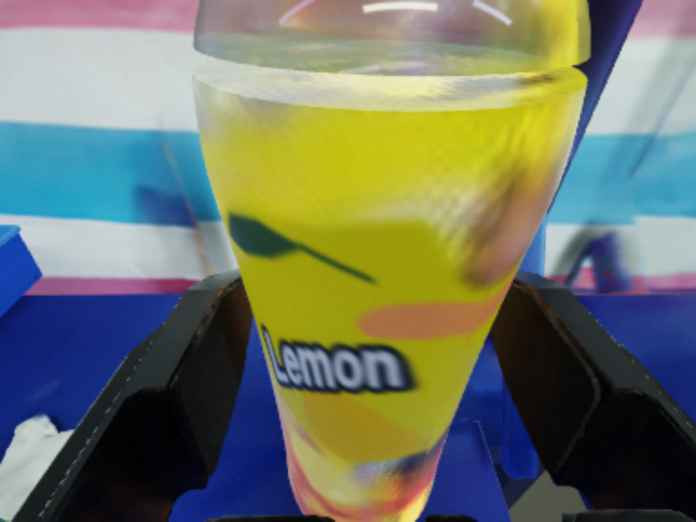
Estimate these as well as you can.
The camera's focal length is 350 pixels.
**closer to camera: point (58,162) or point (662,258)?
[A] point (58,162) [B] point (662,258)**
A

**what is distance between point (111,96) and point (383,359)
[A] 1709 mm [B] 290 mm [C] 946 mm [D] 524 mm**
B

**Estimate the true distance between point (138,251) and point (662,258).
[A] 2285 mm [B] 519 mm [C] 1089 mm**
B

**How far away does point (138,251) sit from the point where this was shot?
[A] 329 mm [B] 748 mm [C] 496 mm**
A

